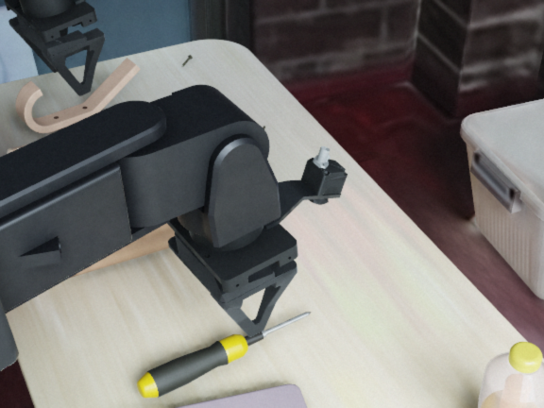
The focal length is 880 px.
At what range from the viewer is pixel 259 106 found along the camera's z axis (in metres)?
1.090

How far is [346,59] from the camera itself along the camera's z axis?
2.009 metres

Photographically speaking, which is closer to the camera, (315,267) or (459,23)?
(315,267)

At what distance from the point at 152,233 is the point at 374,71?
4.301 feet

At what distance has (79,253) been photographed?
1.814 feet

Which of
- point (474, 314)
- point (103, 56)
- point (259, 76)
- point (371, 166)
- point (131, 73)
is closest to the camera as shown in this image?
point (474, 314)

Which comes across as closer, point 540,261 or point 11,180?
point 11,180

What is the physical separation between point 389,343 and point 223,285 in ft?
0.691

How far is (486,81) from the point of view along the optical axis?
6.343 feet

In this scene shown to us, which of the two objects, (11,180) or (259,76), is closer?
(11,180)

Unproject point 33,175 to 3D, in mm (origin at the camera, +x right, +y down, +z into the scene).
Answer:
(-140, -17, 523)

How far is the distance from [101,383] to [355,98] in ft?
4.502

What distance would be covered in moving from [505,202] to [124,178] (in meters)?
0.957

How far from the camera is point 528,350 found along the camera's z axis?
2.041 feet

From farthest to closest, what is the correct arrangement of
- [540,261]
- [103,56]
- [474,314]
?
[103,56] → [540,261] → [474,314]

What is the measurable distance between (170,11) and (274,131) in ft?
3.208

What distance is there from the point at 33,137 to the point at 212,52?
0.287m

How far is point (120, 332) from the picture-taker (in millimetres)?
785

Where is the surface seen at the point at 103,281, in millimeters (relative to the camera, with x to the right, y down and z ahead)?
(-159, 73, 838)

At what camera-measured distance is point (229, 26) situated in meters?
1.950

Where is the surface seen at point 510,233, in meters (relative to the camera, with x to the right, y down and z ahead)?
(0.405, 0.050, 1.492)

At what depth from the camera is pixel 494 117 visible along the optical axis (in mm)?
1553

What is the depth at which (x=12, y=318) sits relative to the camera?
0.799 metres
